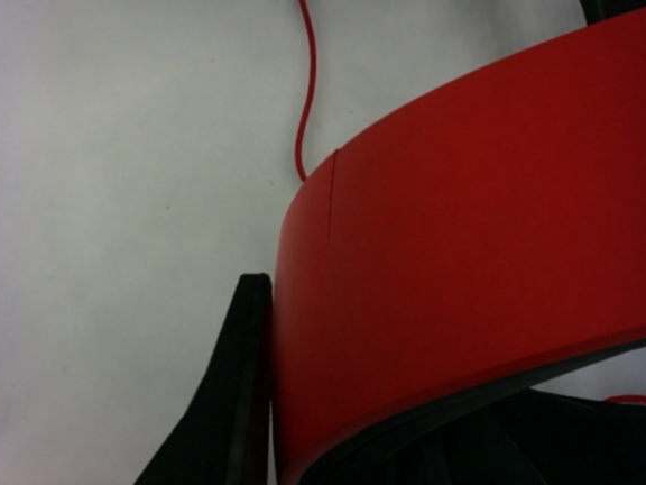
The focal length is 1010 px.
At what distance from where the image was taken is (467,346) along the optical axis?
0.096m

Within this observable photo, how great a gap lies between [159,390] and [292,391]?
0.255 meters

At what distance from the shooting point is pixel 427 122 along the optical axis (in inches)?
4.29

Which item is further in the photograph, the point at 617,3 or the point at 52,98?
the point at 52,98

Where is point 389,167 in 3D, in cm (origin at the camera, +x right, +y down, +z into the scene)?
(0.7, -0.8, 11.2)

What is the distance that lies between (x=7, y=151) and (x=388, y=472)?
1.003 feet

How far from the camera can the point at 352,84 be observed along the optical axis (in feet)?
1.396

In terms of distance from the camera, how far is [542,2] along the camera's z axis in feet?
1.441

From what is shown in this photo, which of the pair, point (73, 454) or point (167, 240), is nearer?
point (73, 454)

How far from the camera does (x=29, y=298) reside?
0.389 m

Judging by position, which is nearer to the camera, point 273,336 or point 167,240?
point 273,336

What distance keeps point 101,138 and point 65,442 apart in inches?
5.05

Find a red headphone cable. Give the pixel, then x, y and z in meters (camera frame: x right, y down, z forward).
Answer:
(313,55), at (-0.004, -0.079, 0.430)

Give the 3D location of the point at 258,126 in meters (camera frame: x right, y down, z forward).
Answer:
(-0.027, -0.048, 0.419)

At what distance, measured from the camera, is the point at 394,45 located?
1.421 ft

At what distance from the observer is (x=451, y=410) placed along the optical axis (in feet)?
0.354

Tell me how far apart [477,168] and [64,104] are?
1.161ft

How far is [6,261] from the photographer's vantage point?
0.397m
